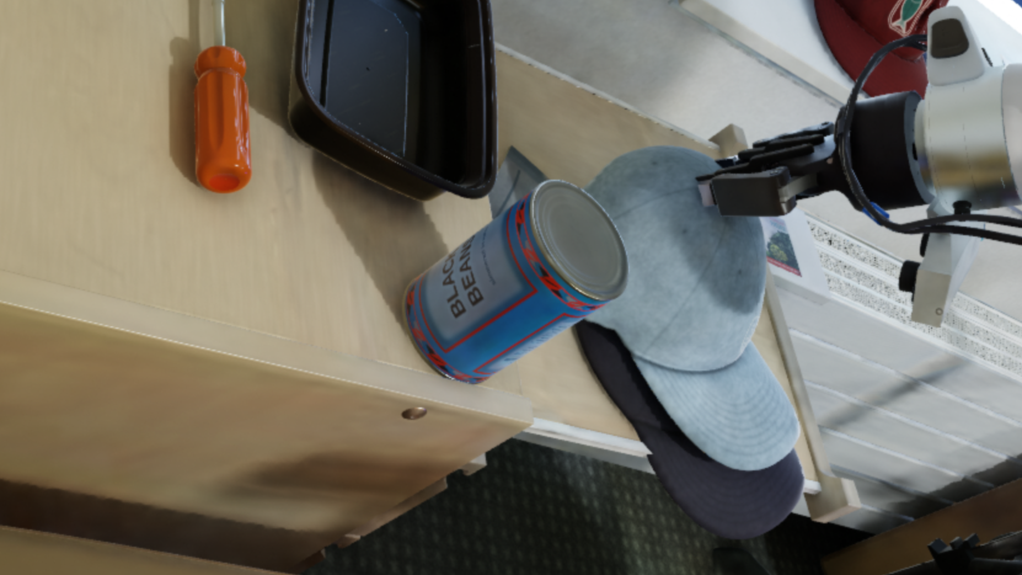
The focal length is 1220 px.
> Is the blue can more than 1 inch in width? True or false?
True
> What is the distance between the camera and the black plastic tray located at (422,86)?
33.0 inches
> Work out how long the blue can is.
5.3 inches
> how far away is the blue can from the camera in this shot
25.4 inches
